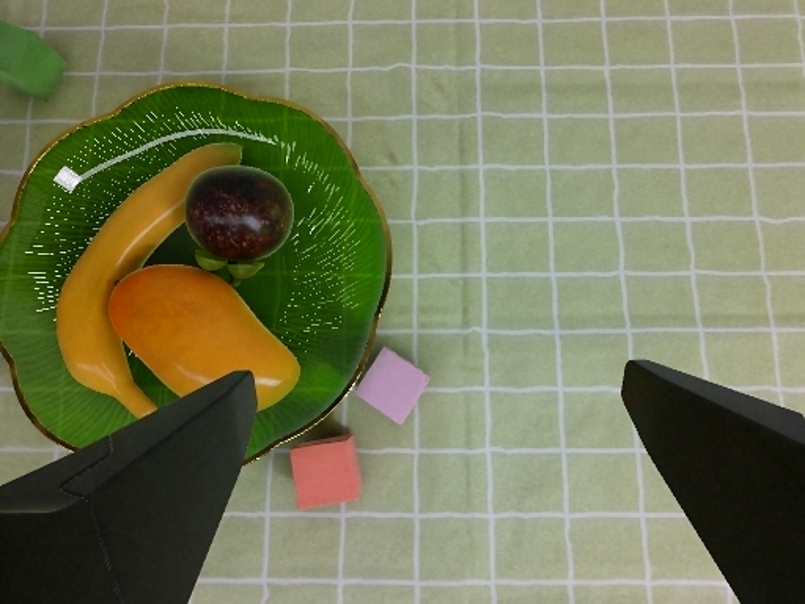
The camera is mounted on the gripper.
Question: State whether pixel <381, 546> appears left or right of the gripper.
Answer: left

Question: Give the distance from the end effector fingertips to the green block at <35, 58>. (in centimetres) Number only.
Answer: 39.1

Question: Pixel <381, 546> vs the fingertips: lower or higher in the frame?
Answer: lower

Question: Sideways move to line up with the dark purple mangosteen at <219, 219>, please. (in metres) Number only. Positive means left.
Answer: 0.108

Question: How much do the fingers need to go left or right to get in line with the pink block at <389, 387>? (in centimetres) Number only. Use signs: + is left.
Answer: 1.4

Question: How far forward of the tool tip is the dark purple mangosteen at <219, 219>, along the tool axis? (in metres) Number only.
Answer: 0.164

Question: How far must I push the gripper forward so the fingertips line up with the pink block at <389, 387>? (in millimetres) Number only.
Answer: 144

